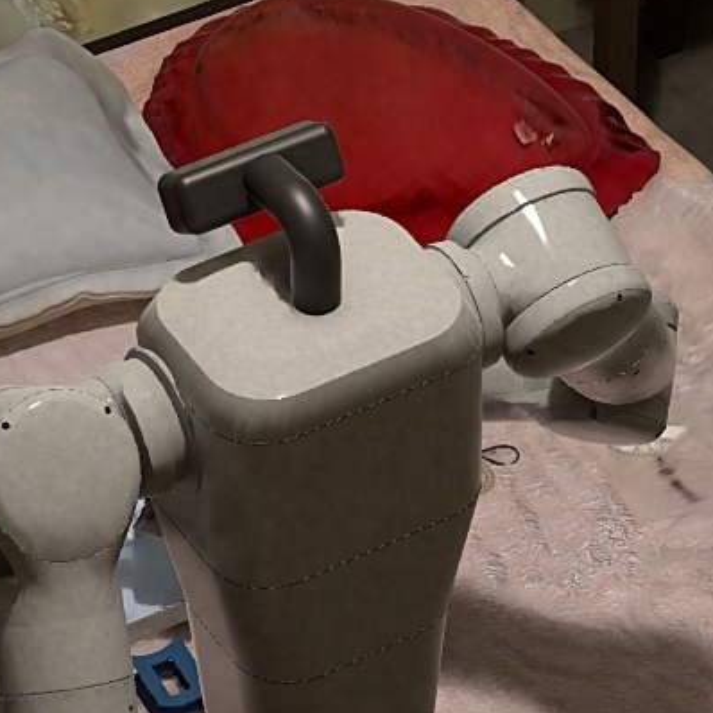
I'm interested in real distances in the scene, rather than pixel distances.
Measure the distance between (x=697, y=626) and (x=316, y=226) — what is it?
0.961 metres

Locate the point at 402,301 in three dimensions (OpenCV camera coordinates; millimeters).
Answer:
(31, -37, 3321)

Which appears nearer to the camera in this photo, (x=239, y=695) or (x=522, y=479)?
(x=239, y=695)

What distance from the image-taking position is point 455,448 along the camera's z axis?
11.069 ft

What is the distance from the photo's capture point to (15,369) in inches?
172.28

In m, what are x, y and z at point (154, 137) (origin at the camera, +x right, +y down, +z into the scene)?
(-0.189, -0.205, 4.602)

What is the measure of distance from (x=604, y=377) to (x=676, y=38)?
1.986 meters

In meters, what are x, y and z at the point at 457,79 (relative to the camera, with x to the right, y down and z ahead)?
(0.094, -0.256, 4.542)

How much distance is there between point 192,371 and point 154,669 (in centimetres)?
83.0

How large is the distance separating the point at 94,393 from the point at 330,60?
50.10 inches

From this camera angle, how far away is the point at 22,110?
14.688ft

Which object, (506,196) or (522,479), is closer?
(506,196)

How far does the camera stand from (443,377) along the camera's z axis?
3322 mm

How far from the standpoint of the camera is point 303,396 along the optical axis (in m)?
3.272

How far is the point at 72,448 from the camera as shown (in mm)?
3271

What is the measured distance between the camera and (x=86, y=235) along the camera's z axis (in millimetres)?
4387

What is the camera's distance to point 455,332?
3.321m

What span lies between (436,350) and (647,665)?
0.850 metres

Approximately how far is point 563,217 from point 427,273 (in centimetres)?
13.2

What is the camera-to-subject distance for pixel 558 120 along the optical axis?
14.883ft
